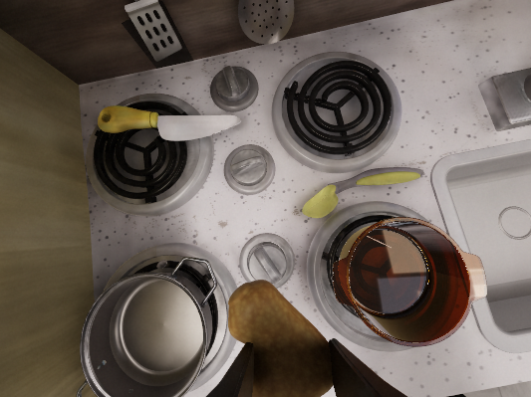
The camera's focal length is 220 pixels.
Please report the distance between the fingertips and the clear brown pot near (420, 296). Give it in millimeters.
142 millimeters
What's the forward offset of the yellow handled knife near (113, 114) from the fingertips along the tool axis (millimeters)?
163 millimeters
how much sideways and how much vertical for the gripper to target the yellow handled knife near (113, 114)
Give it in millimeters.
161 millimeters left / 85 millimeters up
